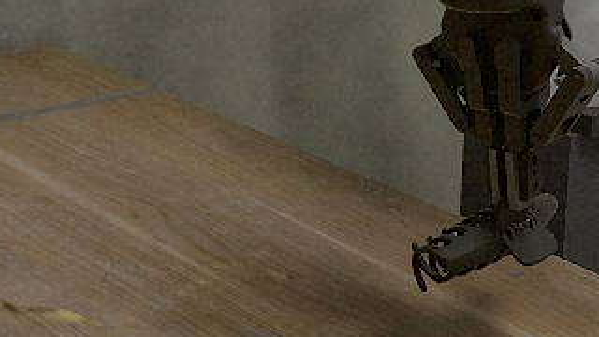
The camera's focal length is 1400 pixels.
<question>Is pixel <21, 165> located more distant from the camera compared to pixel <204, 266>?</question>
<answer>Yep.</answer>
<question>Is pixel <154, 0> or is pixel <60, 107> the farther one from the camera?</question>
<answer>Pixel <154, 0>.</answer>
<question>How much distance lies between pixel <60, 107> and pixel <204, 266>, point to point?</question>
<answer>Approx. 41.9 centimeters.</answer>
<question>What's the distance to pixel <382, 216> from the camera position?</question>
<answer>Approx. 108.0 centimeters.</answer>
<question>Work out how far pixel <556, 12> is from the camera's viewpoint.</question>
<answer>Approx. 77.3 centimeters.</answer>
